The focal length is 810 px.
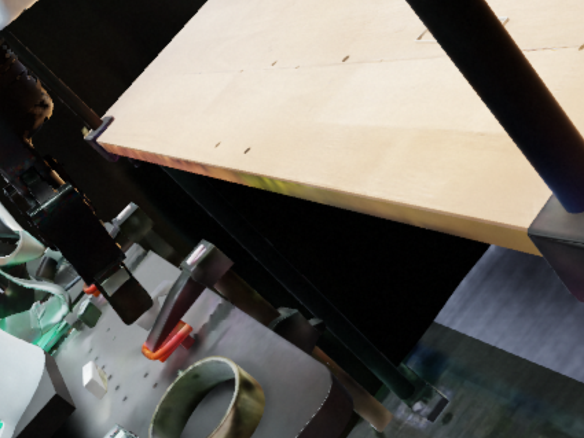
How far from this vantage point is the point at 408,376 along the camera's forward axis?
1.726 m

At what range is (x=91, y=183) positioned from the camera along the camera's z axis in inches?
56.13

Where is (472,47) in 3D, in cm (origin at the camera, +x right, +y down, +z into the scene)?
(8.0, -7.7, 37.7)

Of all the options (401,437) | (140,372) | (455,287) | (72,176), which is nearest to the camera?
(140,372)

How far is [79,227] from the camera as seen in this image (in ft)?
1.369

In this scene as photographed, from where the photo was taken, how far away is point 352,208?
0.652m

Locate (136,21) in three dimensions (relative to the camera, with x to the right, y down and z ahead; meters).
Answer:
(-0.277, -0.353, 1.435)

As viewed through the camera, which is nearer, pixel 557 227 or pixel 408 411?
pixel 557 227

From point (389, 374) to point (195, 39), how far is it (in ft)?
2.533

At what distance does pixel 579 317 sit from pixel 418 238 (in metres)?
0.366

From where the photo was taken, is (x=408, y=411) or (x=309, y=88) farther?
(x=408, y=411)

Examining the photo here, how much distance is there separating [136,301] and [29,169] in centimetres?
10.3

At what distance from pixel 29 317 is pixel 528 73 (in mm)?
621

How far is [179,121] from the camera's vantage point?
1.053 meters

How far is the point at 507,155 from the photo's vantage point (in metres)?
0.522

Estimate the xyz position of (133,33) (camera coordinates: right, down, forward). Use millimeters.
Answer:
(-282, -332, 1436)

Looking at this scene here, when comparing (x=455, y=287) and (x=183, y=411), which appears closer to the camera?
(x=183, y=411)

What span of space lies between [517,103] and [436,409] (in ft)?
4.321

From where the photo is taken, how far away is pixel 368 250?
5.687ft

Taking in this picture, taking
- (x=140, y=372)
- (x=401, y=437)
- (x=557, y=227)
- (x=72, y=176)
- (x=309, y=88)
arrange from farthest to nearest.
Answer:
(x=401, y=437) > (x=72, y=176) > (x=309, y=88) > (x=140, y=372) > (x=557, y=227)

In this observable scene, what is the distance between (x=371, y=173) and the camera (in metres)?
0.620

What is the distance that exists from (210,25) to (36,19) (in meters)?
0.312

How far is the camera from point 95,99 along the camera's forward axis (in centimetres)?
142.0
